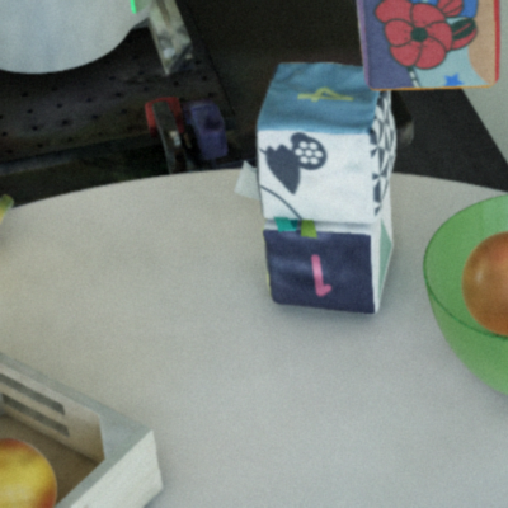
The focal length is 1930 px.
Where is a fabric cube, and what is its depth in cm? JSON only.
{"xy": [337, 123], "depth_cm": 126.7}
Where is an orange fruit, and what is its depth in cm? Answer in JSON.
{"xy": [504, 294], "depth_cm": 128.1}
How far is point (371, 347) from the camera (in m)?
1.338
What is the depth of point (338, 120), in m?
1.270
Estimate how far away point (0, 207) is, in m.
1.422
